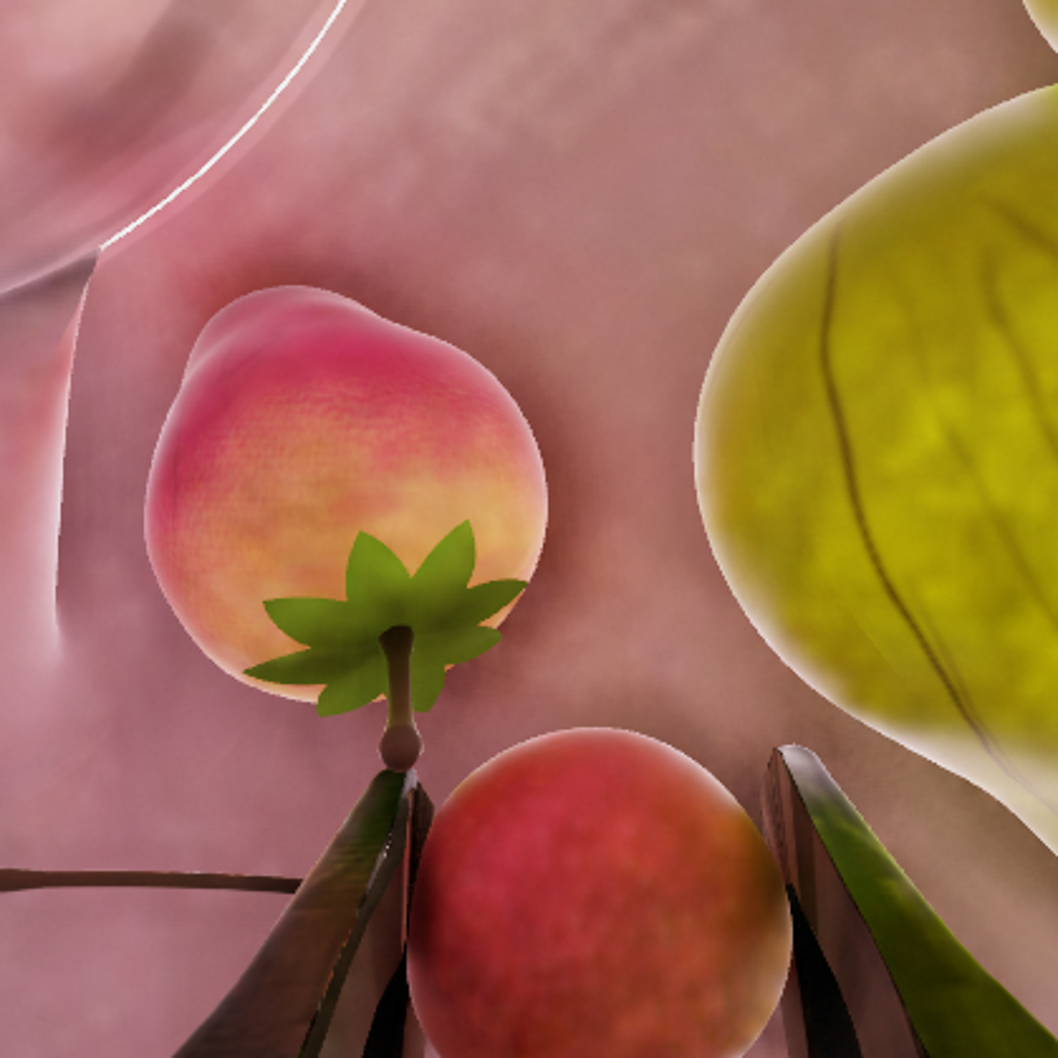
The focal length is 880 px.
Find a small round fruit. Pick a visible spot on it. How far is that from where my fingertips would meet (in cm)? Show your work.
Where the fingertips would meet: pixel (600, 797), depth ≈ 10.5 cm
Small round fruit: pixel (622, 973), depth ≈ 7.6 cm
Ahead = object depth - fingertip depth = 7.6 - 10.5 = -2.9 cm
Right of the fingertips ≈ 0.3 cm
Down from the fingertips ≈ 0.7 cm
Distance = sqrt(ahead^2 + right^2 + down^2) = sqrt((-2.9)^2 + 0.3^2 + 0.7^2) = 3.0 cm
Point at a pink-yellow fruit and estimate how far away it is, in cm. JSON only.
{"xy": [299, 529], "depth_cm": 10.0}
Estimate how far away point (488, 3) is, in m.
0.12
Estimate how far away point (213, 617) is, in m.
0.11
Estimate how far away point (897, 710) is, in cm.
7.7
